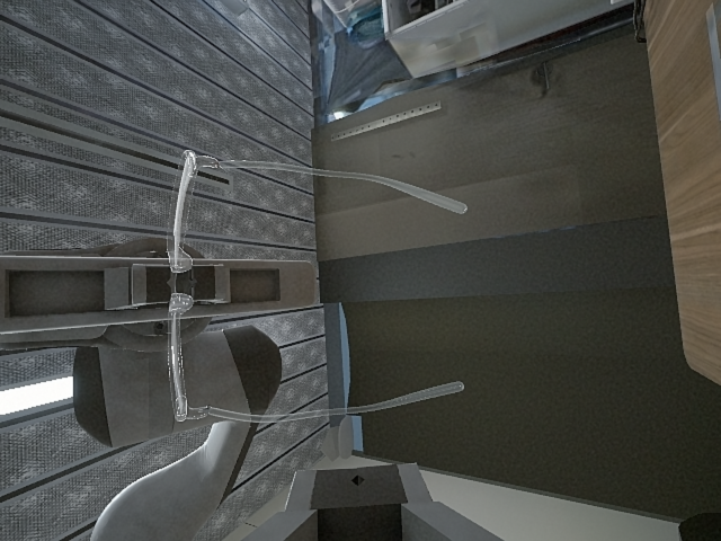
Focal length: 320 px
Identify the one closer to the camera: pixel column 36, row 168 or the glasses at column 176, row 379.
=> The glasses at column 176, row 379
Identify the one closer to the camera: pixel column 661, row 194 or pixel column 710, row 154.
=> Pixel column 710, row 154
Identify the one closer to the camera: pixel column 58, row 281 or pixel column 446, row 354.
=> Pixel column 58, row 281
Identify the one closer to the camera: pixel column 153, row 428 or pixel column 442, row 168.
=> Pixel column 153, row 428
